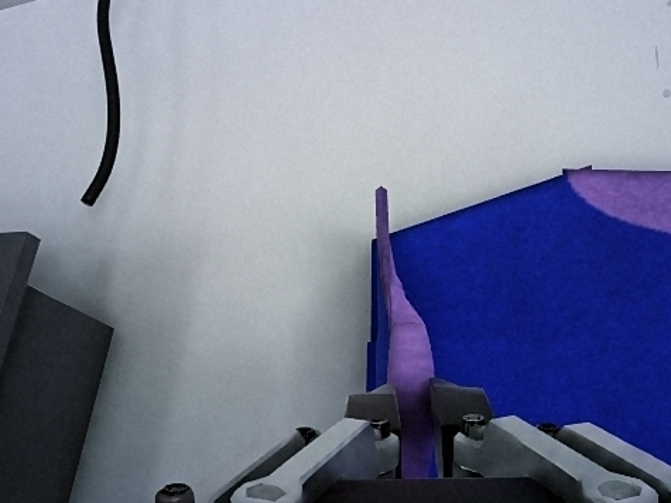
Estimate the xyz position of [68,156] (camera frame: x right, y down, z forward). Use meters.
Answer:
(-0.147, -0.053, 0.448)

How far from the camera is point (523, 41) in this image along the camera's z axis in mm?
357

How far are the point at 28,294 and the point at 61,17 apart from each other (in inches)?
9.31

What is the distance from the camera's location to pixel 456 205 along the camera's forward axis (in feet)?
1.10

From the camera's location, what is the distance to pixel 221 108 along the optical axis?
0.42 meters

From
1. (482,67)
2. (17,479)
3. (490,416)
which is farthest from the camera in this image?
(482,67)

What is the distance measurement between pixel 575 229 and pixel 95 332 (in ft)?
0.71

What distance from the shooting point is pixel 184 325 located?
0.37m

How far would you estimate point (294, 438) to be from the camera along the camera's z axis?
146 millimetres

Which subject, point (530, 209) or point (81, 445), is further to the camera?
point (81, 445)

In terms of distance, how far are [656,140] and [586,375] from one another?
10.0 centimetres

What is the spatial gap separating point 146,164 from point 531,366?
0.762ft

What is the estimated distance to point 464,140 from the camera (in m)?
0.35

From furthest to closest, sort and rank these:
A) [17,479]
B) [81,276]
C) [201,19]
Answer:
[201,19] > [81,276] > [17,479]

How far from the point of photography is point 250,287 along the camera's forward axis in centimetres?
36.2

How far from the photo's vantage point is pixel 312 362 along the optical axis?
1.095ft

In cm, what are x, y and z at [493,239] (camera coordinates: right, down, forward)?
(6.3, -0.5, 31.5)

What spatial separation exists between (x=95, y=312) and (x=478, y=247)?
19.2 cm

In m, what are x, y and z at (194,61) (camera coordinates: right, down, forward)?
(-0.077, -0.103, 0.439)

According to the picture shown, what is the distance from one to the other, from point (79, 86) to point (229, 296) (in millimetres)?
184

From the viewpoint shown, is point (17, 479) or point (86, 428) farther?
point (86, 428)

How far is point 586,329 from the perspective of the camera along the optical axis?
0.942ft

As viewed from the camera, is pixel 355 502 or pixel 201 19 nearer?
pixel 355 502
